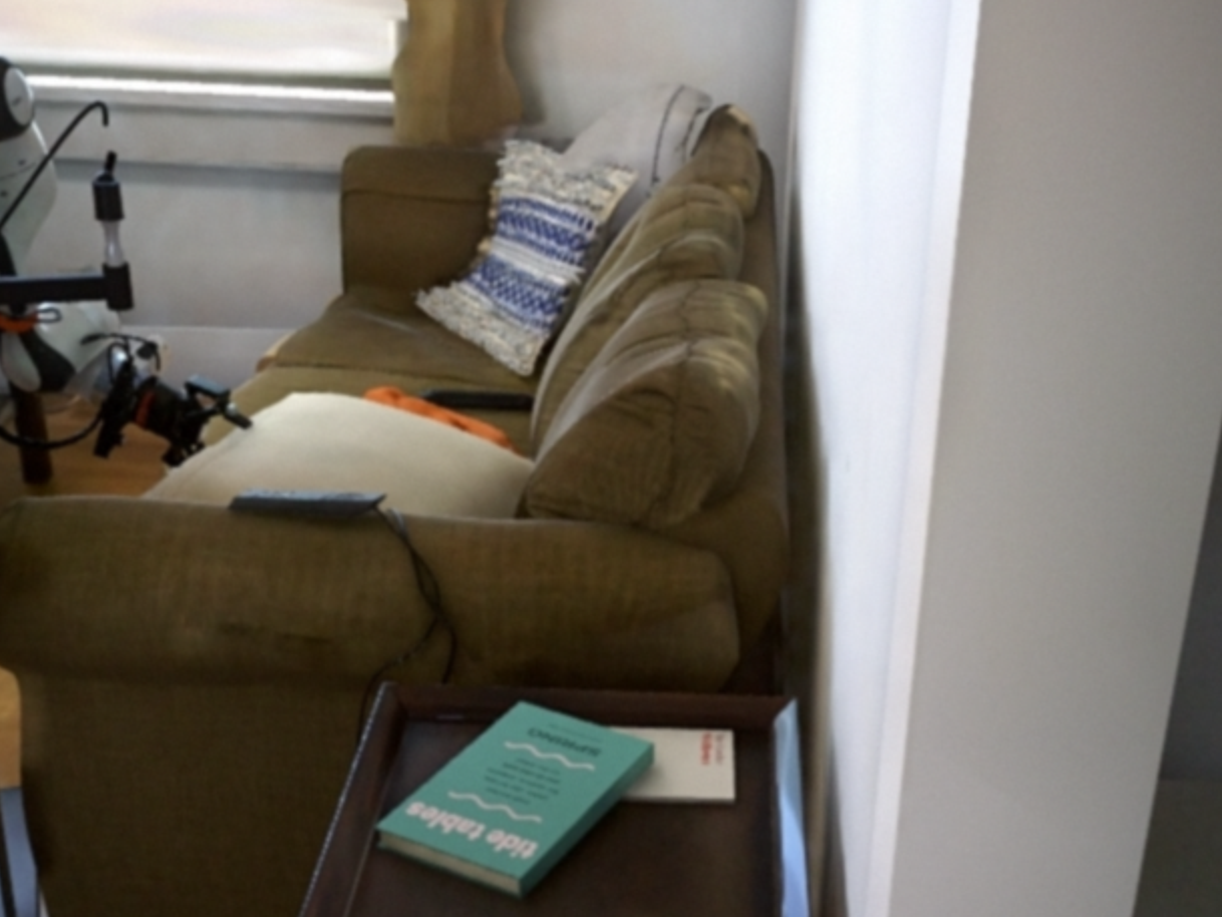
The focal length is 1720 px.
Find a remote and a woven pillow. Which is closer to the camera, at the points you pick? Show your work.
Remote: at (352, 504), depth ~ 199.2 cm
Woven pillow: at (520, 312), depth ~ 341.4 cm
Depths: 199.2 < 341.4
Answer: remote
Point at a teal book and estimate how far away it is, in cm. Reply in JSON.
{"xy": [510, 819], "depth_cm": 155.3}
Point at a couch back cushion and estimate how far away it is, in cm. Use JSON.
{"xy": [689, 352], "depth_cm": 212.6}
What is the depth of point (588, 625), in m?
1.962
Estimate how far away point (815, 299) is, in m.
2.485
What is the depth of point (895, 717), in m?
1.073
